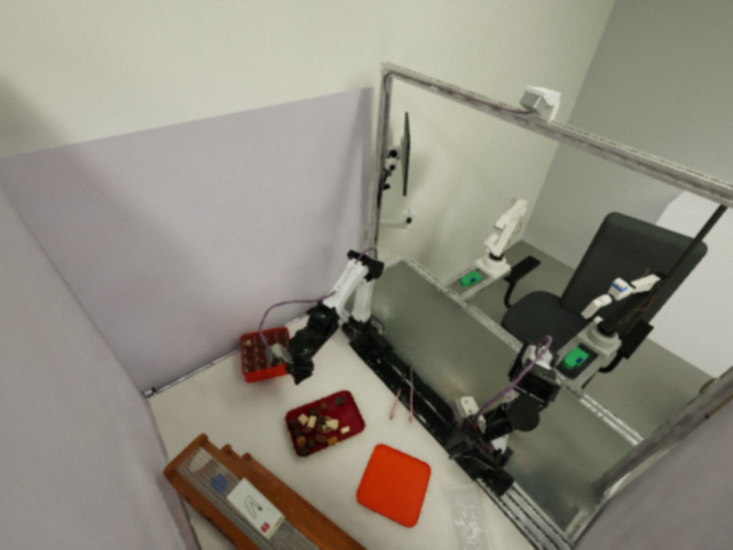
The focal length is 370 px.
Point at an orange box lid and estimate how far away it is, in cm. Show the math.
Position in the image: (393, 479)
Edges: (382, 515), (408, 454)
Apparent span = sqrt((408 - 382)**2 + (515 - 454)**2) = 66 px
True span ~ 18.7 cm
Distance from the camera = focal length * true span / apparent span = 370 * 18.7 / 66 = 104.8 cm
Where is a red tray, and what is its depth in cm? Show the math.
Position in the image: (349, 418)
Edges: (289, 437), (359, 409)
Apparent span = sqrt((359 - 289)**2 + (437 - 409)**2) = 75 px
True span ~ 24.3 cm
Distance from the camera = focal length * true span / apparent span = 370 * 24.3 / 75 = 119.9 cm
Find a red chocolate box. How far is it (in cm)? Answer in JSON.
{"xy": [249, 376], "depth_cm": 133.2}
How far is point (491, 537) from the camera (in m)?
1.034
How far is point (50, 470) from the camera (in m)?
0.402
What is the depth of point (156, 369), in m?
1.308
